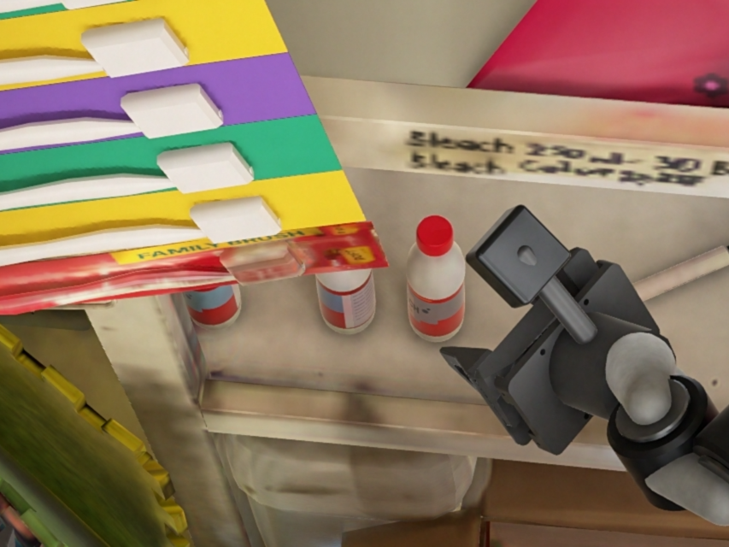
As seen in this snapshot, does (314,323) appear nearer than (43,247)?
No

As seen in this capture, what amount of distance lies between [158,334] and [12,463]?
0.763ft

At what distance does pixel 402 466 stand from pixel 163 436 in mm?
178

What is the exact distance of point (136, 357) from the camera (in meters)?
1.28

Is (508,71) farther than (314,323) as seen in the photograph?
No

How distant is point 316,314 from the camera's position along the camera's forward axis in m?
1.40

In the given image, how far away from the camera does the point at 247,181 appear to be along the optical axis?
864 millimetres

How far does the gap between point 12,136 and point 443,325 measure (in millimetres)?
576

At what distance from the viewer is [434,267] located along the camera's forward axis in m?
1.28

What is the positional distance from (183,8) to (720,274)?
72.9 centimetres

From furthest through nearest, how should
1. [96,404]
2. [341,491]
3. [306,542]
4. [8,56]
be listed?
[96,404] → [306,542] → [341,491] → [8,56]

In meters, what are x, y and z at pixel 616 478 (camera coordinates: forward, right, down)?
(1.476, 0.194, 0.157)

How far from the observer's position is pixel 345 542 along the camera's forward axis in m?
1.51

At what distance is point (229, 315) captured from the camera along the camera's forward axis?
138.1 cm

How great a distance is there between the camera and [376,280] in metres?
1.41

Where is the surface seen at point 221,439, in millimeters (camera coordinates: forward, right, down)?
(1456, -108, 126)

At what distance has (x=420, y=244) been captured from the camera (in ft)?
4.13
